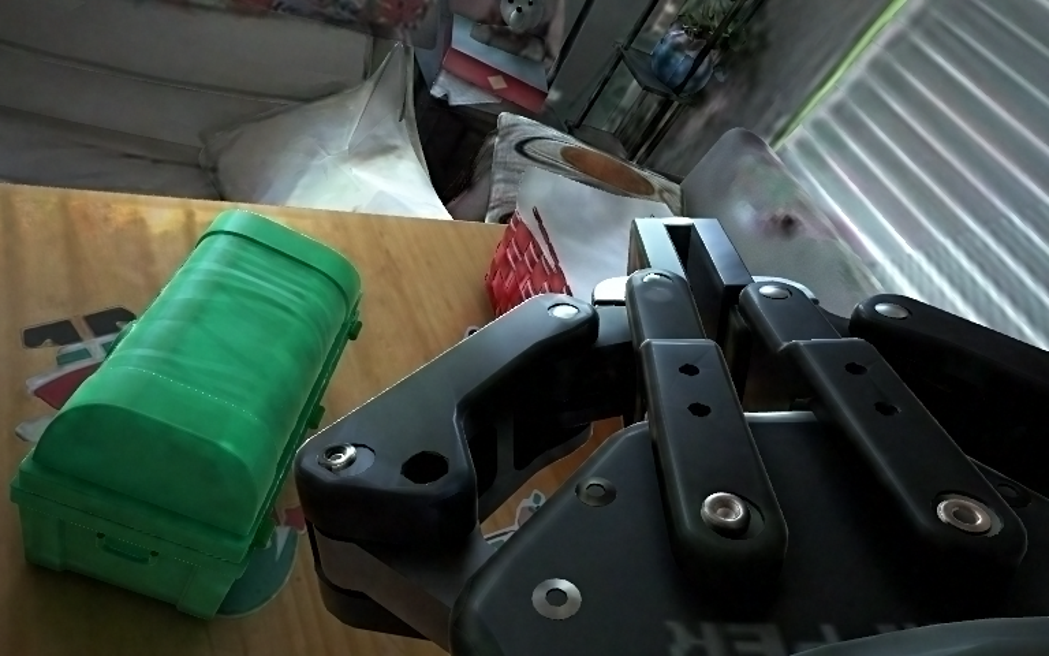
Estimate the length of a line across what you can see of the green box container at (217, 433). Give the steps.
True size ≈ 15.0 cm
Edges: (107, 582), (273, 221)
Apparent size = √((273 − 107)² + (582 − 221)²) = 397 px
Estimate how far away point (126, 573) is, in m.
0.259
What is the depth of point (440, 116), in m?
1.580
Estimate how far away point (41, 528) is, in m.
0.239
